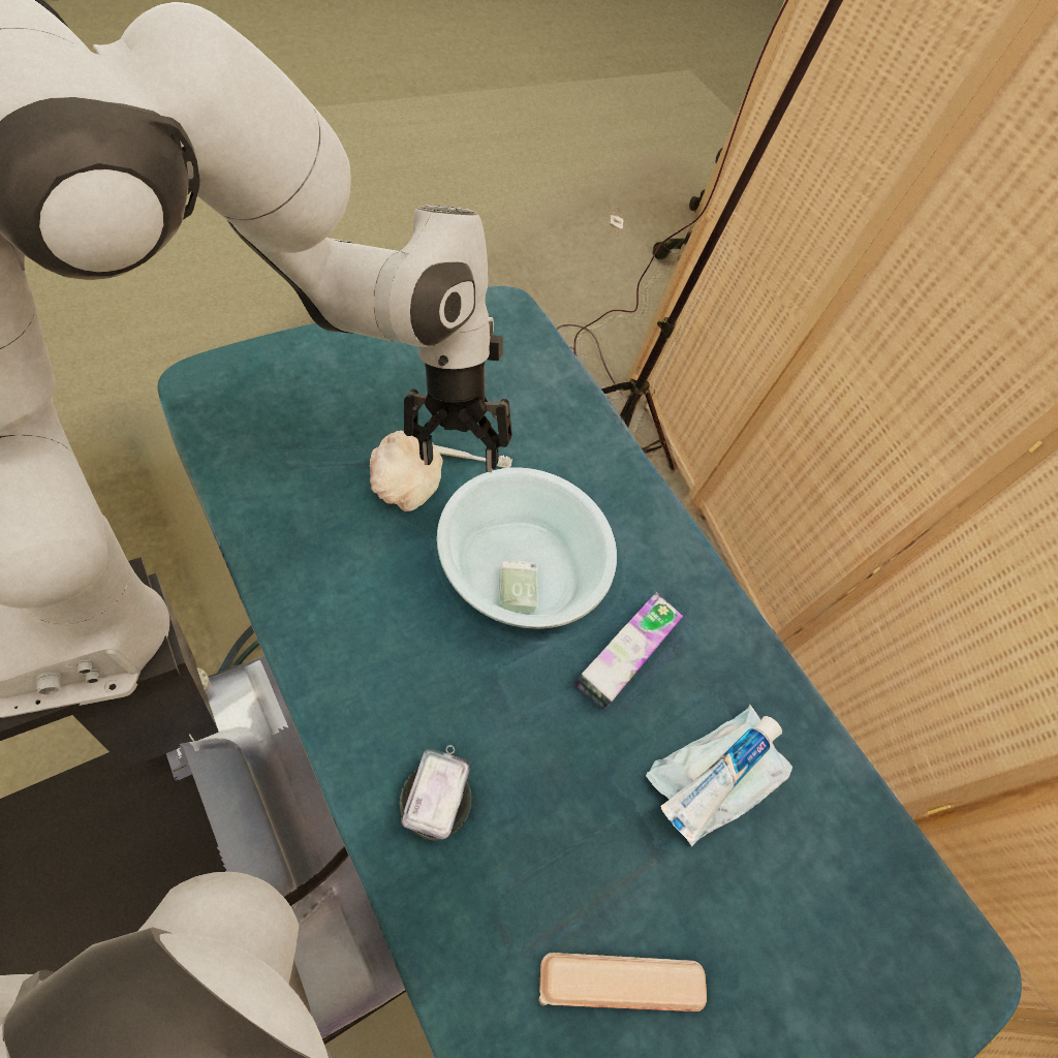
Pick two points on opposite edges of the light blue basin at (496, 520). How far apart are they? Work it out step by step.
True size ≈ 26.0 cm
Edge pixels: (440, 519), (613, 577)
Apparent size = sqrt((613 - 440)^2 + (577 - 519)^2) = 182 px
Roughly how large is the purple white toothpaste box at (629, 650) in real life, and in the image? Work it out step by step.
True size ≈ 18.9 cm
Edge pixels: (587, 697), (671, 605)
Apparent size = sqrt((671 - 587)^2 + (697 - 605)^2) = 125 px
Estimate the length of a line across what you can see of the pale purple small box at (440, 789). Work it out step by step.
True size ≈ 6.2 cm
Edge pixels: (414, 781), (462, 797)
Apparent size = sqrt((462 - 414)^2 + (797 - 781)^2) = 51 px
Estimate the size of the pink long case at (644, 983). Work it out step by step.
True size ≈ 19.3 cm
Edge pixels: (542, 978), (705, 987)
Apparent size = sqrt((705 - 542)^2 + (987 - 978)^2) = 163 px
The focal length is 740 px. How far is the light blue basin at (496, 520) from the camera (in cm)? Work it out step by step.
Depth = focal length * true size / apparent size = 740 * 26.0 / 182 = 105.7 cm
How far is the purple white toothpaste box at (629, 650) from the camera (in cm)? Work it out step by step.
Depth = focal length * true size / apparent size = 740 * 18.9 / 125 = 111.9 cm
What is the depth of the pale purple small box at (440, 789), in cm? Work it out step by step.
Depth = focal length * true size / apparent size = 740 * 6.2 / 51 = 90.0 cm
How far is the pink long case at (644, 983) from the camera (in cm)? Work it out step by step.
Depth = focal length * true size / apparent size = 740 * 19.3 / 163 = 87.6 cm
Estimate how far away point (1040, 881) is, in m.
1.273
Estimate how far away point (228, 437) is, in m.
1.140
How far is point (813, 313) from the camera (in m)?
1.656
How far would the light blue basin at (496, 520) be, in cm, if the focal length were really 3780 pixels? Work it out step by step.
Depth = focal length * true size / apparent size = 3780 * 26.0 / 182 = 540.0 cm
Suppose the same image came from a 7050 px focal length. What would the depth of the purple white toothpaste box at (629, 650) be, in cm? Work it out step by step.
Depth = focal length * true size / apparent size = 7050 * 18.9 / 125 = 1066.0 cm
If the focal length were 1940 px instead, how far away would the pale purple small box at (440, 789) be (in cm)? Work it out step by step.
Depth = focal length * true size / apparent size = 1940 * 6.2 / 51 = 235.8 cm
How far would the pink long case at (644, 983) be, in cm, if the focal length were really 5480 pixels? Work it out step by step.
Depth = focal length * true size / apparent size = 5480 * 19.3 / 163 = 648.9 cm
